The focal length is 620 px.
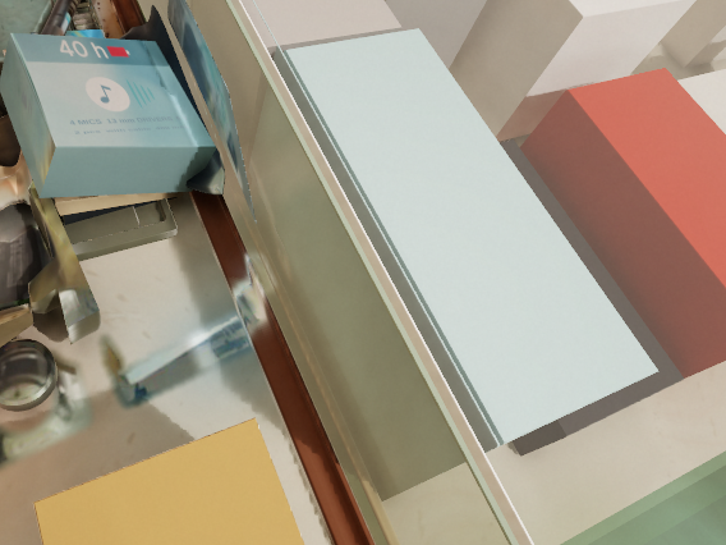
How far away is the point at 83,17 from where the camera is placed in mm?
465

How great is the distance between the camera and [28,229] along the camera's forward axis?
1.177 ft

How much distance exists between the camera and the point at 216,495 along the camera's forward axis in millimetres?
245

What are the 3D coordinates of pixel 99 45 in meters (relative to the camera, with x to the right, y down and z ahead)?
(-0.167, -0.144, 0.367)

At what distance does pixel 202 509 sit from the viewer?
241 mm

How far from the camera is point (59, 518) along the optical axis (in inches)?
8.81

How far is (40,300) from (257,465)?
0.524 feet

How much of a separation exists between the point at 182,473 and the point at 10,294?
17.4 cm

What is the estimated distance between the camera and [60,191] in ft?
1.106

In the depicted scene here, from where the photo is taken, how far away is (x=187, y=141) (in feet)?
1.193

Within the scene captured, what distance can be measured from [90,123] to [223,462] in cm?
20.1

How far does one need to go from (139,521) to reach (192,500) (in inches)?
0.81

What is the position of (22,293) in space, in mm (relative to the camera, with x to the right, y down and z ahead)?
(-198, 13, 340)

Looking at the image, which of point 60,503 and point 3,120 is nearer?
point 60,503

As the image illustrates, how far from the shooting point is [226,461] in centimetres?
25.2
